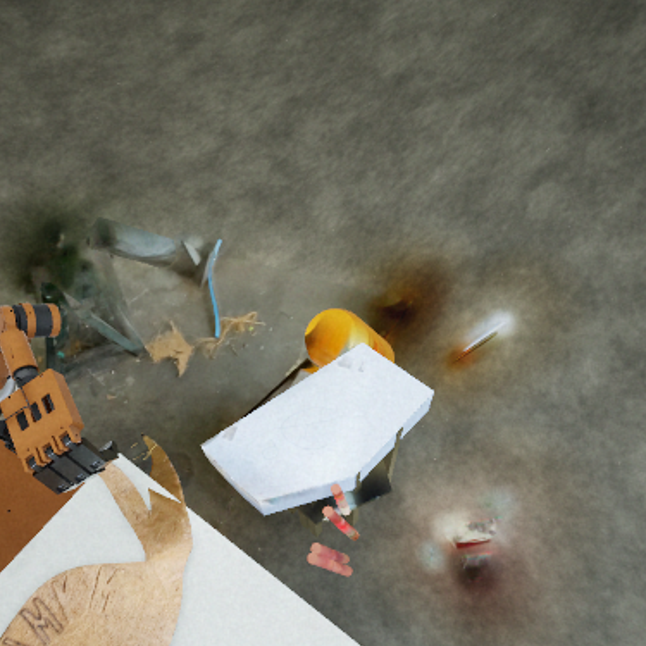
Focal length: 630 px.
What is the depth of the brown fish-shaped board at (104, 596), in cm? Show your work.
Real size ≈ 28.9 cm
Edge pixels: (63, 572), (172, 637)
Apparent size = sqrt((172 - 63)^2 + (637 - 572)^2) = 127 px
Depth = focal length * real size / apparent size = 630 * 28.9 / 127 = 143.4 cm
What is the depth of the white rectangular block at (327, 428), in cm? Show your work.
Real size ≈ 53.7 cm
Edge pixels: (237, 485), (411, 375)
Apparent size = sqrt((411 - 237)^2 + (485 - 375)^2) = 206 px
Depth = focal length * real size / apparent size = 630 * 53.7 / 206 = 164.2 cm
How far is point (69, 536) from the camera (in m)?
1.449
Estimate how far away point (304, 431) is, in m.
1.627
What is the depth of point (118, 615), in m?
1.358
